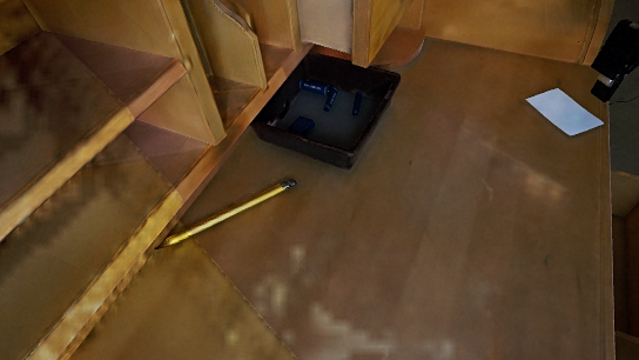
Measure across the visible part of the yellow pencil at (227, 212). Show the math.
True span ≈ 17.8 cm
Edge pixels: (155, 248), (295, 180)
Span in pixels = √((295 - 155)² + (248 - 180)²) = 156 px
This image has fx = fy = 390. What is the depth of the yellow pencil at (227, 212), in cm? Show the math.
Distance = focal length × true span / span in pixels = 390 × 17.8 / 156 = 44.5 cm
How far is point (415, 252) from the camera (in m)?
0.420
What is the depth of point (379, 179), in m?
0.488
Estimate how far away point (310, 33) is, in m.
0.402
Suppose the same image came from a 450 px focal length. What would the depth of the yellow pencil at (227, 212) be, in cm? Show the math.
Distance = focal length × true span / span in pixels = 450 × 17.8 / 156 = 51.3 cm
